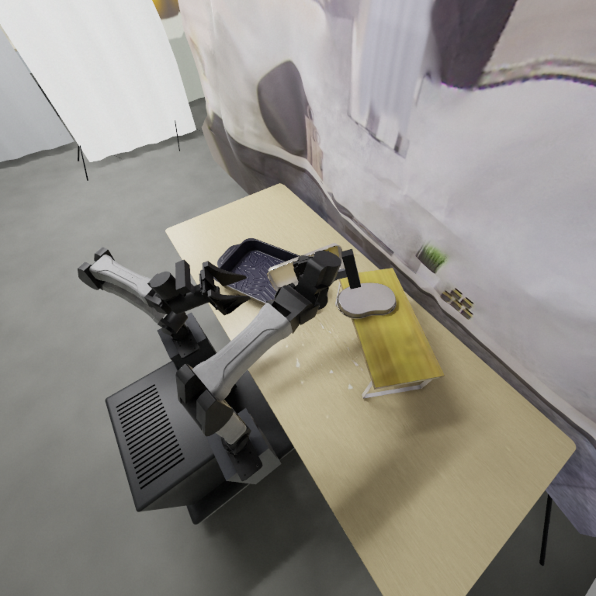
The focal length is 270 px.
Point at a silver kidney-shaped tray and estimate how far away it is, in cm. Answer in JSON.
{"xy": [355, 303], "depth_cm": 87.9}
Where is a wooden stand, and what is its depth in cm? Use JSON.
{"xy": [389, 341], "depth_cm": 82.4}
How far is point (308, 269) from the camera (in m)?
0.53
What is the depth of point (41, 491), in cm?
136.9
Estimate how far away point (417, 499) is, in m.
0.74
